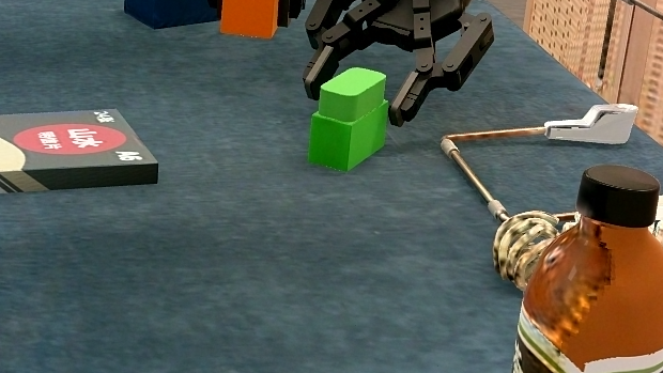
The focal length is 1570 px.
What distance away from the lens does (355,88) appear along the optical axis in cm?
109.5

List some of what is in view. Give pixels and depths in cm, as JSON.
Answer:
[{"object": "green block", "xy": [345, 95], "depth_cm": 108.0}]

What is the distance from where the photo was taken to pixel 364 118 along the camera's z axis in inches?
43.37

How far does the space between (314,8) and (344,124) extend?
0.457 feet

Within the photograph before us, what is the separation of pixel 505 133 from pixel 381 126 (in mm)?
101

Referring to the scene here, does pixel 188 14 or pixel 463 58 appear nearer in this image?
pixel 463 58

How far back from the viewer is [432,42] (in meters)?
1.172

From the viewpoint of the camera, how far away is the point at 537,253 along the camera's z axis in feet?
3.091

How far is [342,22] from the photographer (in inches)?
46.25

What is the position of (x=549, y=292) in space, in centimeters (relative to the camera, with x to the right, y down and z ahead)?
(8.8, 4.3, 63.4)

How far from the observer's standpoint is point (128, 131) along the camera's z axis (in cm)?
109.1

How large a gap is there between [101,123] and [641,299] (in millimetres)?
562

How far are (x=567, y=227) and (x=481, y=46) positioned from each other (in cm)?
23.8

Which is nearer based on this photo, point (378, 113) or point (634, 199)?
point (634, 199)

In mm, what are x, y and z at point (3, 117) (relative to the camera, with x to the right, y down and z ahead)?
(-229, -49, 1097)

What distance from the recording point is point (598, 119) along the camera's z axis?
3.868 feet

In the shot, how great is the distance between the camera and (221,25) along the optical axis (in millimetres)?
939
